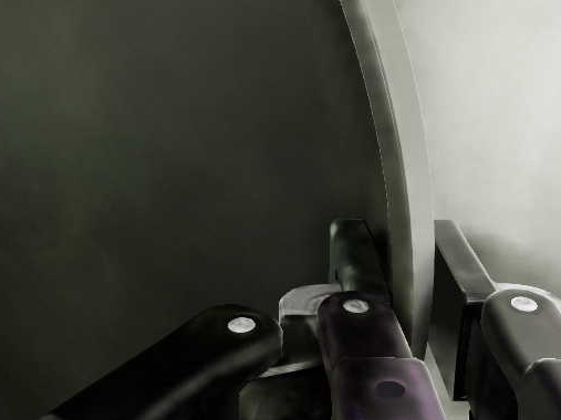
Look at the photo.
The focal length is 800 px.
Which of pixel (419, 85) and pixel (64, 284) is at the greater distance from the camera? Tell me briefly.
Pixel (64, 284) is further away.
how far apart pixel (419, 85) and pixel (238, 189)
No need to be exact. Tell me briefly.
Roughly 5 cm in a straight line.
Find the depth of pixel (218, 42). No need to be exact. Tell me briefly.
The camera is 18 cm from pixel (218, 42).
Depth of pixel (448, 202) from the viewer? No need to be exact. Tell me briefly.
Its depth is about 18 cm.
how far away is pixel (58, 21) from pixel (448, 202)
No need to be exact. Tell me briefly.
Roughly 11 cm.
